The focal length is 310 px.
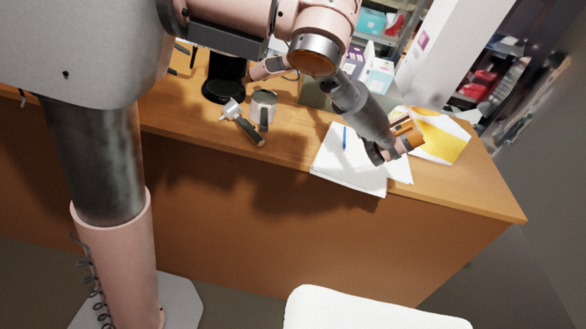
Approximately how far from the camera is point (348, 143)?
1.071 metres

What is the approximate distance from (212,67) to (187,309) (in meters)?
1.047

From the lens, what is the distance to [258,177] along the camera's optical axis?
1.030 metres

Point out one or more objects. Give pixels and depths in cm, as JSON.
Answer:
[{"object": "teal carton", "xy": [375, 25], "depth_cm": 217.0}, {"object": "white notebook", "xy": [334, 157], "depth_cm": 99.4}, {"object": "metal portafilter", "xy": [229, 108], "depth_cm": 99.0}]

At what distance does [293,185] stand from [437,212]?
0.489 meters

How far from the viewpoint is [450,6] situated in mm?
1031

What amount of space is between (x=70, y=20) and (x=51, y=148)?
85.2cm

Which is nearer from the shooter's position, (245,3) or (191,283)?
(245,3)

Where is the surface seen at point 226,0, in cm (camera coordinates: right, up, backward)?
(-8.5, 20.9, -39.8)

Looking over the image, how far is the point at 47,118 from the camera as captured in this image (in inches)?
21.61

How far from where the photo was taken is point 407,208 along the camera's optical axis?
1047mm

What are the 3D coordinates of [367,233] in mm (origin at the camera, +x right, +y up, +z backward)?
(276, -255, -1154)

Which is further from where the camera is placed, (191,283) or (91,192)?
(191,283)

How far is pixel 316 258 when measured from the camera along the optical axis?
1295 millimetres

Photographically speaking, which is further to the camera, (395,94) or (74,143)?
(395,94)

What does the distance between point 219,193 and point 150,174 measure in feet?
0.792

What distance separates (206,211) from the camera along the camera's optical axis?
1.171 metres

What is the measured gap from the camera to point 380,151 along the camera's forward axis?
0.703 m
